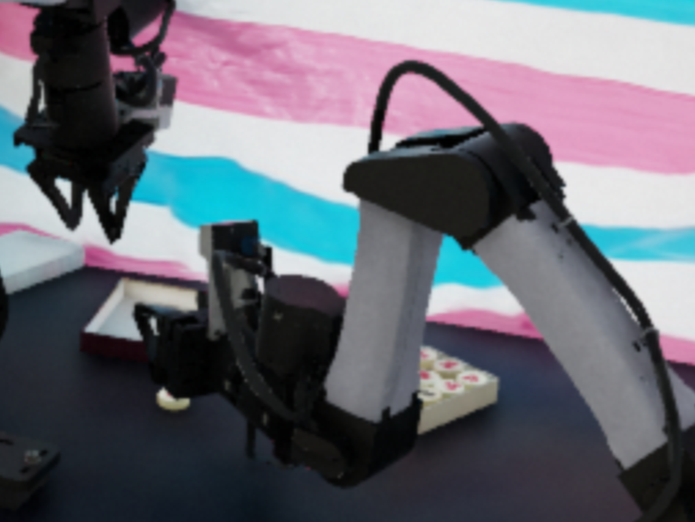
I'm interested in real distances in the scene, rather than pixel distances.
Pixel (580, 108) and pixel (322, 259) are 29 centimetres apart.
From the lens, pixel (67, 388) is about 256 centimetres away.
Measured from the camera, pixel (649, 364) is 218 centimetres away.
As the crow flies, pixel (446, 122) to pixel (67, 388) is 40 centimetres.
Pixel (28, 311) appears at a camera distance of 269 centimetres.
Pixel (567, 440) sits 254 centimetres from the camera.
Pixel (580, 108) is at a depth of 259 centimetres.
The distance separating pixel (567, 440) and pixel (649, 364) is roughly 36 centimetres.
